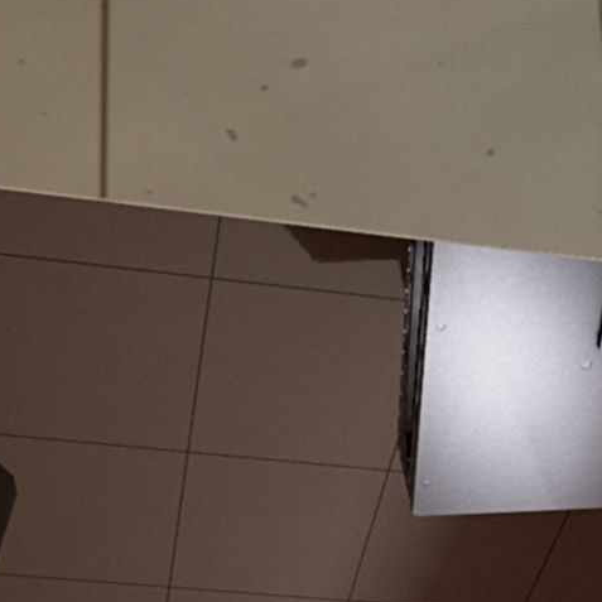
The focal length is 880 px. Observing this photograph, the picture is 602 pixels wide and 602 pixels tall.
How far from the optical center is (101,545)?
177.4 cm

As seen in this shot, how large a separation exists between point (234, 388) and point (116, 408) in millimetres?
217

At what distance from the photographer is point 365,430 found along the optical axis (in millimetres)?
1643

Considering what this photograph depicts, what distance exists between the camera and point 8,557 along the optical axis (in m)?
1.777

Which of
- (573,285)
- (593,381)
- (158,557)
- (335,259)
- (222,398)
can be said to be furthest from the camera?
(158,557)

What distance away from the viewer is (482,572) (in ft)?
6.169

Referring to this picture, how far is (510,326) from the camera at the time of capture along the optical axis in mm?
998

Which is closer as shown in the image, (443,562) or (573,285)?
(573,285)

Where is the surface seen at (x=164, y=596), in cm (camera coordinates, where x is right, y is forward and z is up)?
(-29.2, 186.9, -63.0)

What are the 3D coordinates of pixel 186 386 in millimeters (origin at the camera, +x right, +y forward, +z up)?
(-206, 1562, -153)

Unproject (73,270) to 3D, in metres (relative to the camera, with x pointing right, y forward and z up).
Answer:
(-0.371, 1.417, 0.049)

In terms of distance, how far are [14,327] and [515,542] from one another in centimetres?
109.4

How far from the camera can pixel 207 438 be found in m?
1.632

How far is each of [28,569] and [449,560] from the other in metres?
0.877

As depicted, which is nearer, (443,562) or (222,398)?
(222,398)

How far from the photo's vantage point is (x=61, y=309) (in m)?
1.457

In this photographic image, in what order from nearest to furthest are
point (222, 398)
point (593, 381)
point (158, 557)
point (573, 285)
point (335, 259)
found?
point (573, 285) → point (593, 381) → point (335, 259) → point (222, 398) → point (158, 557)

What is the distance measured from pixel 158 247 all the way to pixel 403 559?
884mm

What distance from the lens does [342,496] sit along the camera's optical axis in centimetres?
173.4

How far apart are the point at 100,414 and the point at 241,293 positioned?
367mm

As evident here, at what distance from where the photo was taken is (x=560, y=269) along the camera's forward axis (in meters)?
0.960

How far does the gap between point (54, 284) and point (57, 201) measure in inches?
6.07
